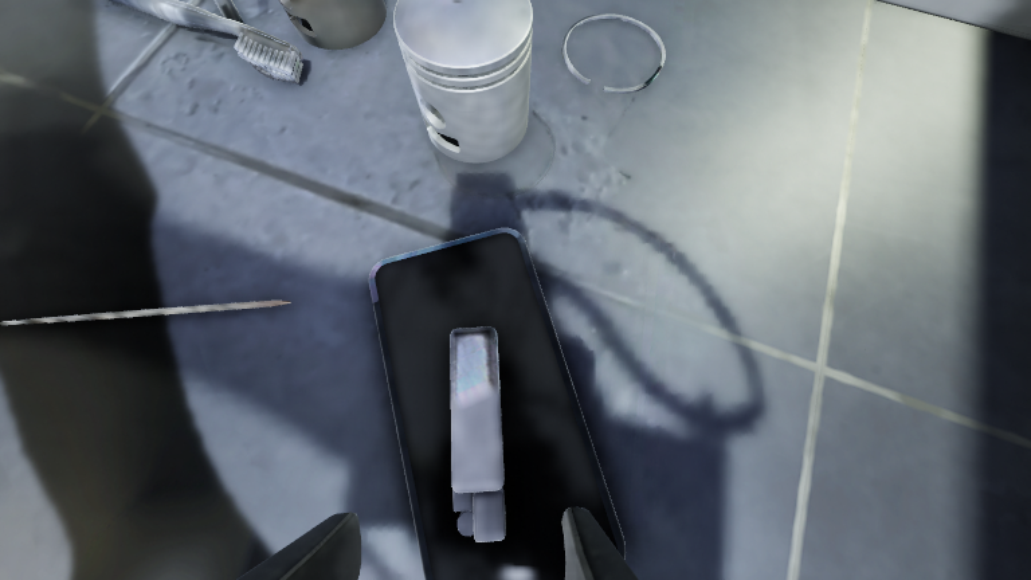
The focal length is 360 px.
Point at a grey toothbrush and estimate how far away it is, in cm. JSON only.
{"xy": [289, 65], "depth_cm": 19.9}
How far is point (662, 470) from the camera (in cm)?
15.3
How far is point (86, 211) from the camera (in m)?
0.19
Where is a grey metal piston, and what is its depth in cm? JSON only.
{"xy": [478, 65], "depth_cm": 14.0}
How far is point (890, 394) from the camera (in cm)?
16.3
